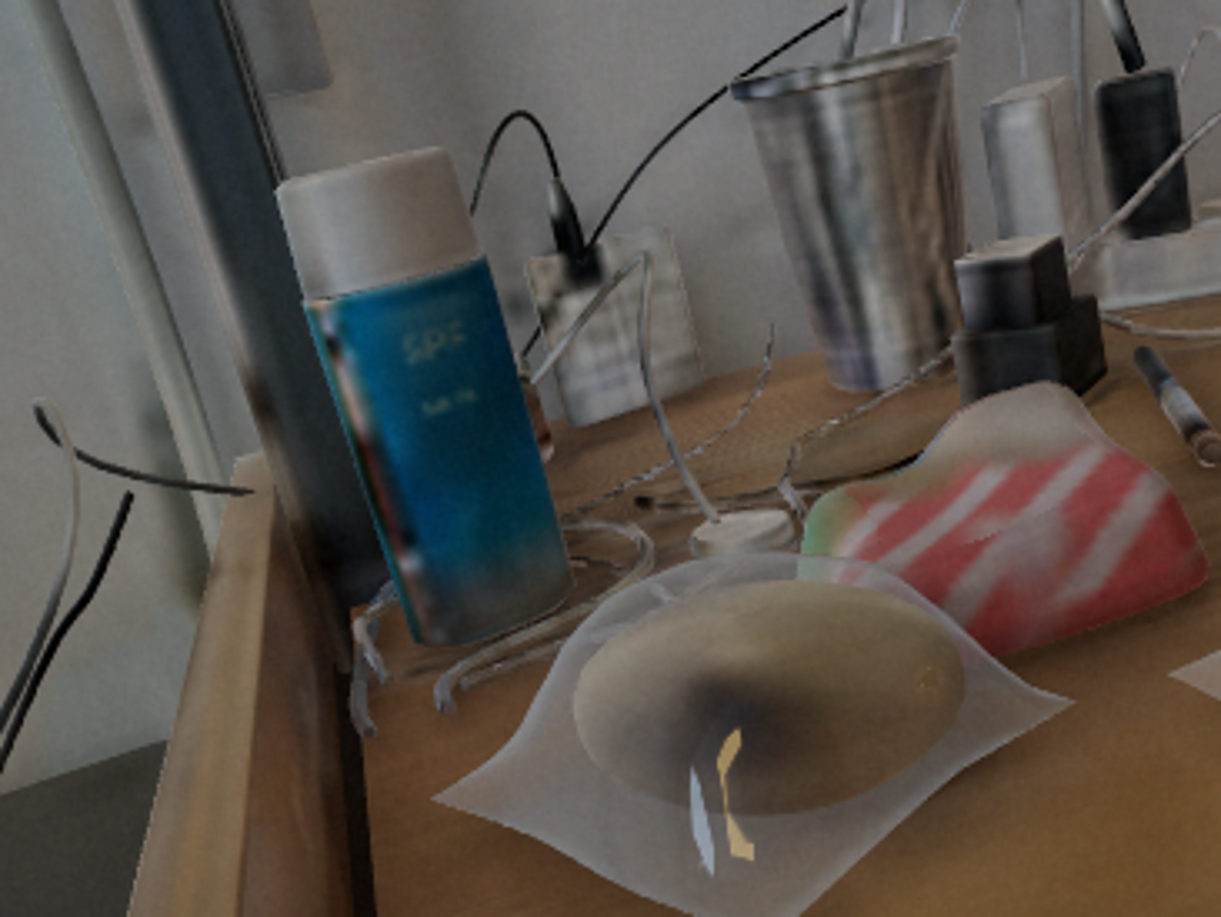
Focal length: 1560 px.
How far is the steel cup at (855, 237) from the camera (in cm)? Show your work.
Actual span ≈ 6.9 cm
Edges: (784, 253), (966, 213)
Span in pixels = √((966 - 784)² + (253 - 213)²) = 186 px
Distance = focal length · actual span / span in pixels = 1560 · 6.9 / 186 = 57.9 cm
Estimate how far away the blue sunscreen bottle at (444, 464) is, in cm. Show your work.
Actual span ≈ 9.4 cm
Edges: (395, 283), (491, 636)
Span in pixels = √((491 - 395)² + (636 - 283)²) = 366 px
Distance = focal length · actual span / span in pixels = 1560 · 9.4 / 366 = 40.1 cm
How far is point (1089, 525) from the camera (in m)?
0.336
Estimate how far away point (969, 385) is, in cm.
52.3
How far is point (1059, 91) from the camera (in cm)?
59.9
